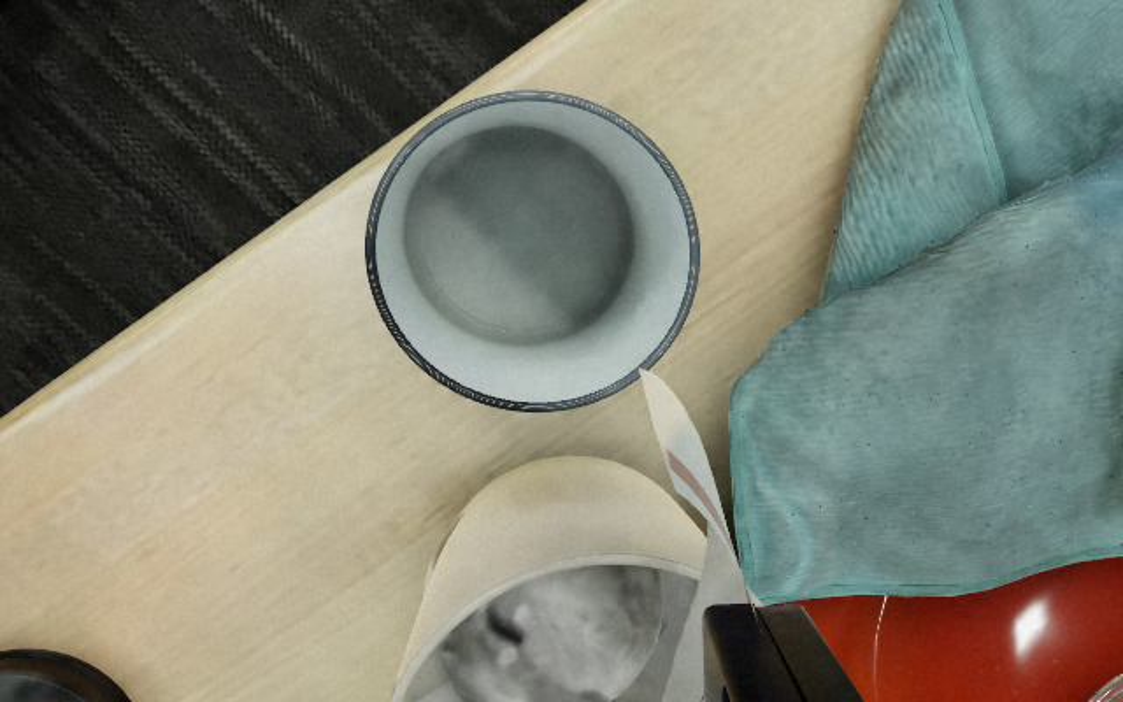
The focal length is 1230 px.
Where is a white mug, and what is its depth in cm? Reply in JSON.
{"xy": [553, 195], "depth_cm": 35.8}
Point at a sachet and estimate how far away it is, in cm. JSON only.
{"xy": [665, 413], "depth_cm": 19.7}
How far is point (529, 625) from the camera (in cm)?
34.7
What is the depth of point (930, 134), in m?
0.341
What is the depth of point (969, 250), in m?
0.326
